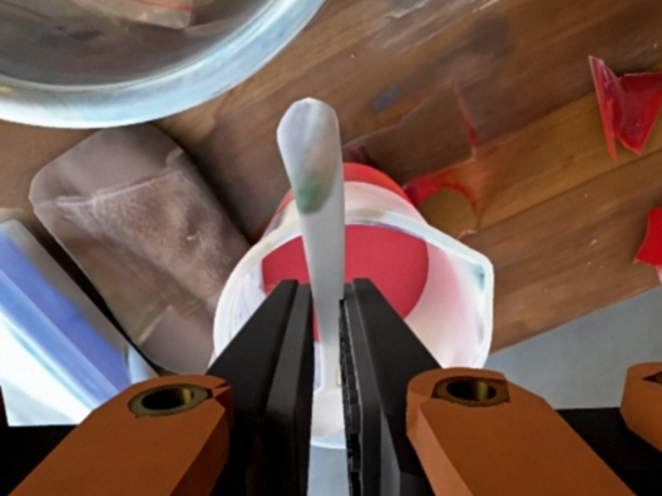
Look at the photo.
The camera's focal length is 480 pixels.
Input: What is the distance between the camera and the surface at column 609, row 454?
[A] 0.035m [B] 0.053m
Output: [A]
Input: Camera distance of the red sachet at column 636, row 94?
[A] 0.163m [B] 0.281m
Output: [B]
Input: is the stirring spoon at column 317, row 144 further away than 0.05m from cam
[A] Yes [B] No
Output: [A]
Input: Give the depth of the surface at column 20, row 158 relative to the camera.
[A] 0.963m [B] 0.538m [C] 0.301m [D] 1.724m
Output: [C]
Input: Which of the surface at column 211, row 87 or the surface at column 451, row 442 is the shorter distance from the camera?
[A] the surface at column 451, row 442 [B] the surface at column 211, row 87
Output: [A]
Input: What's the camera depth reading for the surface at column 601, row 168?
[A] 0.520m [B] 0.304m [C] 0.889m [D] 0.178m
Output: [B]
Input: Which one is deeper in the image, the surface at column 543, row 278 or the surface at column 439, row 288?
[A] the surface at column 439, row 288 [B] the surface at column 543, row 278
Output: [B]
